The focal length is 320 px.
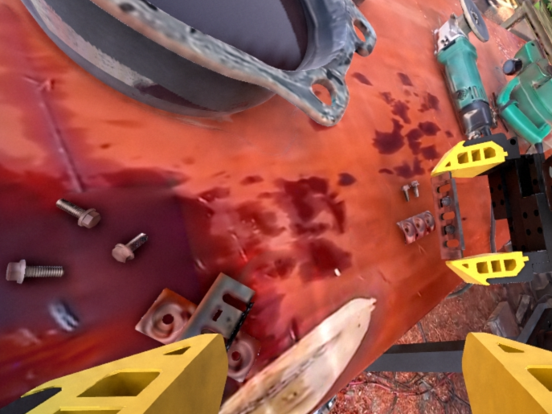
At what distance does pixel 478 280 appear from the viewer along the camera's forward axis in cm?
24.8

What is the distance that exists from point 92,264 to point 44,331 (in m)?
0.041

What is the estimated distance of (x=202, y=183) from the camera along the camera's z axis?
0.274m

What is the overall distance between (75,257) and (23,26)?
15.7cm

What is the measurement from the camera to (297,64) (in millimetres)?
283

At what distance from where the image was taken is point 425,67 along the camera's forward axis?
572mm

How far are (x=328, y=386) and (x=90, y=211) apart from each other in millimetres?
212

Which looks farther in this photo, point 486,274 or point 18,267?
point 486,274

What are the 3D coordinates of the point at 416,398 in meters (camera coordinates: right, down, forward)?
(0.618, 0.829, 1.216)

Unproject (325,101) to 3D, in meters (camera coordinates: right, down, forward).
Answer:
(0.068, -0.124, 0.387)

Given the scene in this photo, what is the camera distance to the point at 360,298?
30.2 cm

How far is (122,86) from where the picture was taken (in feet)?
0.833

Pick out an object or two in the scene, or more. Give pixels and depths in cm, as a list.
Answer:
- green angle grinder [454, 41]: 57.0 cm
- screw [19, 271]: 19.7 cm
- green electric planer [524, 102]: 68.9 cm
- slotted metal plate [440, 199]: 28.0 cm

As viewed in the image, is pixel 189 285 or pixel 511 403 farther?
pixel 189 285

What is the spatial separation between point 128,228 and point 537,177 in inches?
13.10

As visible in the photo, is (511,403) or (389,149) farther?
(389,149)

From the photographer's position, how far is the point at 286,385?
0.240 meters

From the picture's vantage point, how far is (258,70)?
196 millimetres
